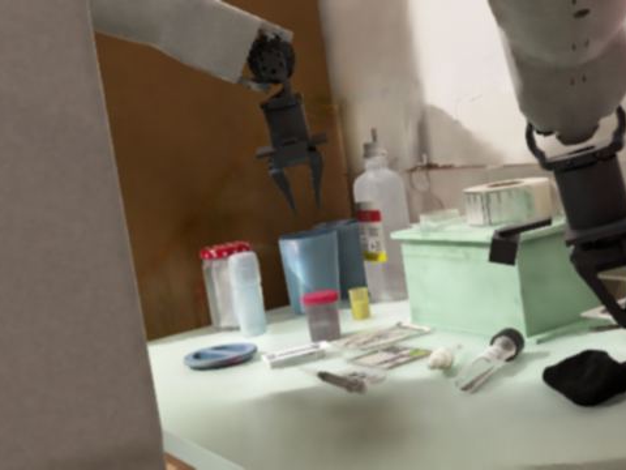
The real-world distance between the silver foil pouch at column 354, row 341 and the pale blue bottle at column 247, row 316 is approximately 8 inches.
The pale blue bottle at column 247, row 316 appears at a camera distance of 51 inches.
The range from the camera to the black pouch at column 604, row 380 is 32 inches.
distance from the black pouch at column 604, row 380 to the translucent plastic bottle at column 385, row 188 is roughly 24 inches
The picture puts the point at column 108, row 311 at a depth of 22 inches.
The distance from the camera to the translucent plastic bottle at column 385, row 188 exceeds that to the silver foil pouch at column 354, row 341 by 8 inches.
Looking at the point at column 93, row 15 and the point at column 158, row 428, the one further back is the point at column 93, row 15.
